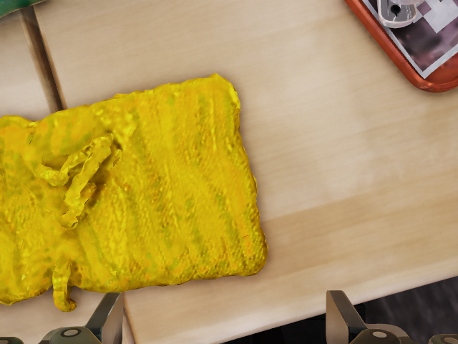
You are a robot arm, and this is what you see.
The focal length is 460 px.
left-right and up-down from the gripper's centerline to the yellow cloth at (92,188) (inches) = left: 4, then up: 1
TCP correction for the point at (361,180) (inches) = right: 5, then up: 1
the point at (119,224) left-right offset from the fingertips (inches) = left: 4
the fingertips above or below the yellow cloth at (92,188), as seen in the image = below
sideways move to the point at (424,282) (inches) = right: 7
